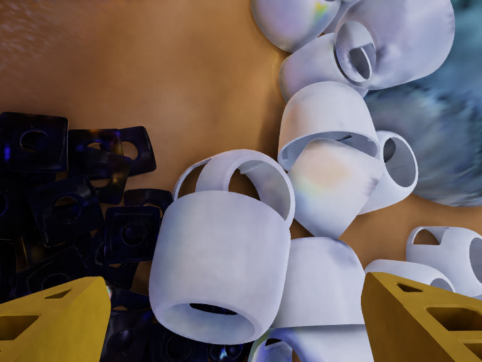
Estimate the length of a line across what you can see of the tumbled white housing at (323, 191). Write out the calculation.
Real size ≈ 5.7 cm
Endpoints: (302, 225), (352, 147)
Size in the image = sqrt((352 - 302)^2 + (225 - 147)^2) = 93 px
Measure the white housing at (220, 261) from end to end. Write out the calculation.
Real size ≈ 7.4 cm
Endpoints: (204, 342), (234, 192)
Size in the image = sqrt((234 - 204)^2 + (342 - 192)^2) = 153 px
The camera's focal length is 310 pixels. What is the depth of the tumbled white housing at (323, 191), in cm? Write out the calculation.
Depth = focal length * real size / size in the image = 310 * 5.7 / 93 = 19.0 cm
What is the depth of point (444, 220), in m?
0.34
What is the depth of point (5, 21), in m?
0.16
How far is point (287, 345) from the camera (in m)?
0.20
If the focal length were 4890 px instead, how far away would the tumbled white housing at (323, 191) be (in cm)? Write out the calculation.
Depth = focal length * real size / size in the image = 4890 * 5.7 / 93 = 299.7 cm
